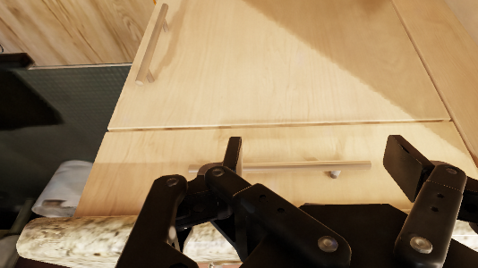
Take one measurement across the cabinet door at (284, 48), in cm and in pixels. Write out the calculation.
Real size ≈ 46.3 cm
Edge pixels: (136, 53), (412, 45)
Size in the image = sqrt((412 - 136)^2 + (53 - 45)^2) = 276 px
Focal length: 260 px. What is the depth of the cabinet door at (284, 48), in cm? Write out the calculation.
Depth = focal length * real size / size in the image = 260 * 46.3 / 276 = 43.6 cm
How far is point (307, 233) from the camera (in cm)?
7.6
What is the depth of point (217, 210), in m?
0.114
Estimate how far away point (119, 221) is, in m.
0.256
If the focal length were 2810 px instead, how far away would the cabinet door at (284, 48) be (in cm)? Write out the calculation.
Depth = focal length * real size / size in the image = 2810 * 46.3 / 276 = 471.4 cm
